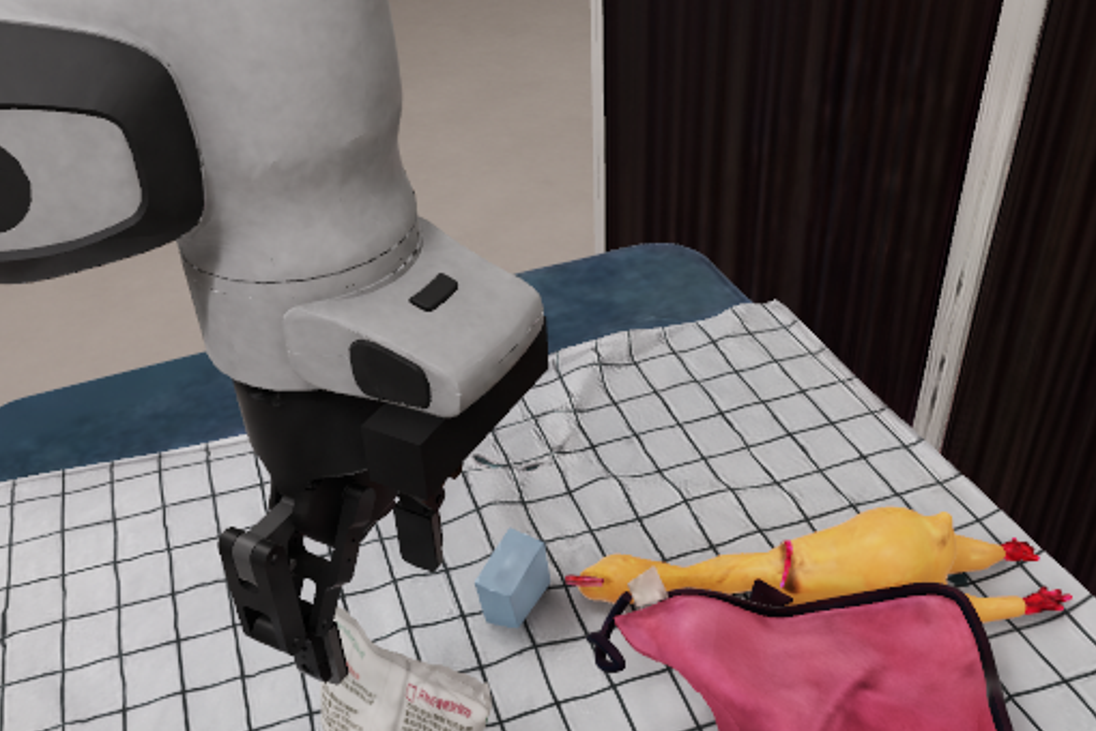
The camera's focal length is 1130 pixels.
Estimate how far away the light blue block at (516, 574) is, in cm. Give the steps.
True size ≈ 6.9 cm
Opposite edges: (485, 621), (540, 539)
Size in pixels = √((540 − 485)² + (621 − 539)²) = 99 px
Depth = focal length × true size ÷ size in pixels = 1130 × 6.9 ÷ 99 = 78.8 cm
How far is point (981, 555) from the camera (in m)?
0.781
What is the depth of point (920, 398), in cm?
142.5
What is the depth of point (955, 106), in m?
1.219
